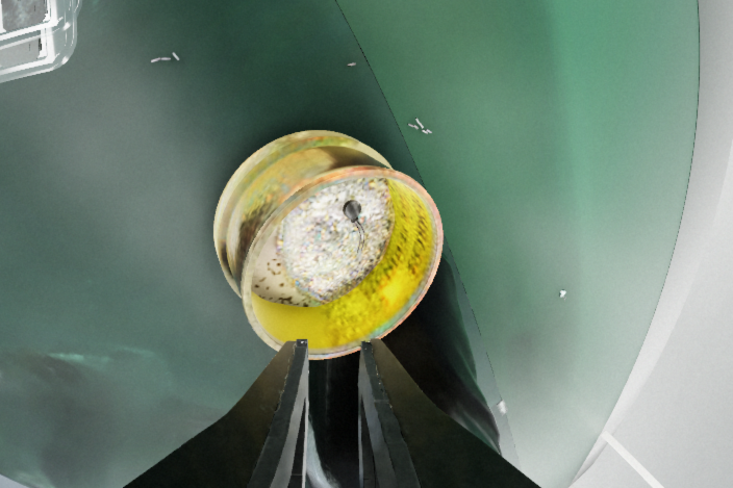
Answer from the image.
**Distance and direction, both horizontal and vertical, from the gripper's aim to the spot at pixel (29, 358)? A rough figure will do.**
left: 0.15 meters, down: 0.05 meters

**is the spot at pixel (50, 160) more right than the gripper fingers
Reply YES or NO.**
NO

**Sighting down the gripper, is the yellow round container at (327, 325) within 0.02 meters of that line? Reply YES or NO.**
NO

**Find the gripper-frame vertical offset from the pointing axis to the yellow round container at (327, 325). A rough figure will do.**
down: 0.04 meters

